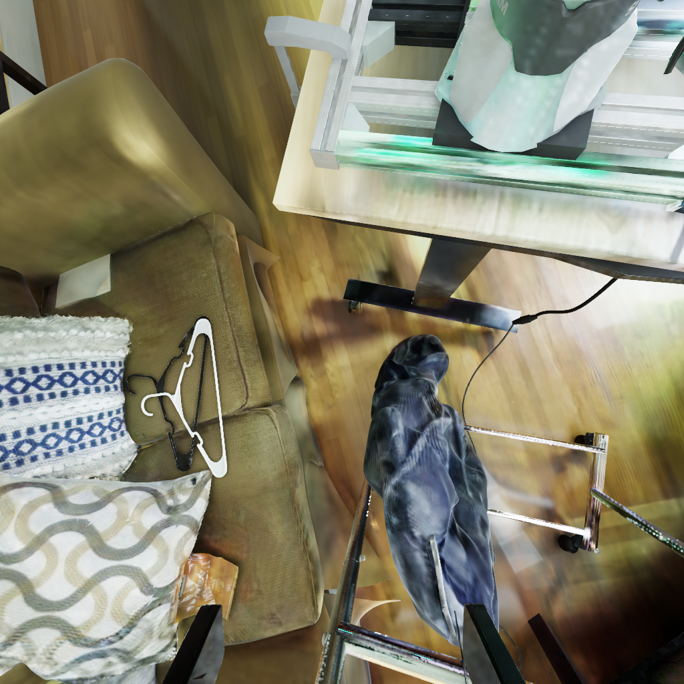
How far apart are the jaw tips and the metal clothes rack at pixel (339, 624) in cm? Digits only. 29.1
Please say if the spot at (527, 112) is on the left or right of the tool. right
Which of these is nearer to the robot's fingertips: the spot at (493, 30) or the spot at (391, 491)? spot at (391, 491)
Using the camera on my hand, how far up or down is the spot at (527, 112) from where I point in cm? Digits only. Count down as positive. -32.8
In gripper-forward terms, how far away is the spot at (527, 112) from the tips in cm? Digits only. 21.5
